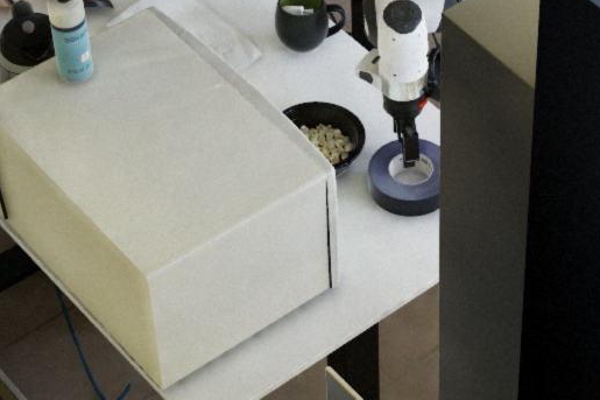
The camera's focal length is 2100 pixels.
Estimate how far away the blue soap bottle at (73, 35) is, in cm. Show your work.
True size ≈ 6.1 cm
Opposite edges: (53, 39), (88, 33)
Size in the image = √((88 − 53)² + (39 − 33)²) = 36 px
Distance from the camera = focal length × true size ÷ size in the image = 2100 × 6.1 ÷ 36 = 355.8 cm
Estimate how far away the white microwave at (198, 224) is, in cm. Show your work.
True size ≈ 60.6 cm
Opposite edges: (47, 60), (282, 315)
Size in the image = √((282 − 47)² + (315 − 60)²) = 347 px
Distance from the camera = focal length × true size ÷ size in the image = 2100 × 60.6 ÷ 347 = 366.7 cm
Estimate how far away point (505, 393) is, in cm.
244.0
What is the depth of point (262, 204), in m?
3.420
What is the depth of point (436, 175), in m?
3.804
